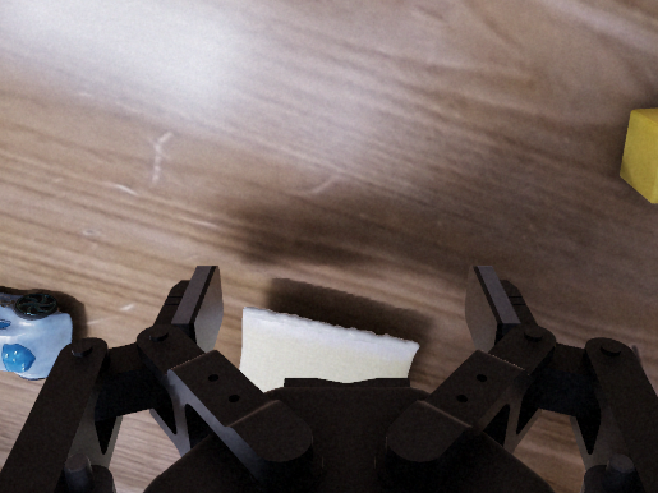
the surface at [520, 289] depth from viewpoint: 23.2 centimeters
the surface at [612, 460] distance to camera: 11.6 centimeters
farther item, the surface at [604, 74] vs the surface at [528, 411]: the surface at [604, 74]
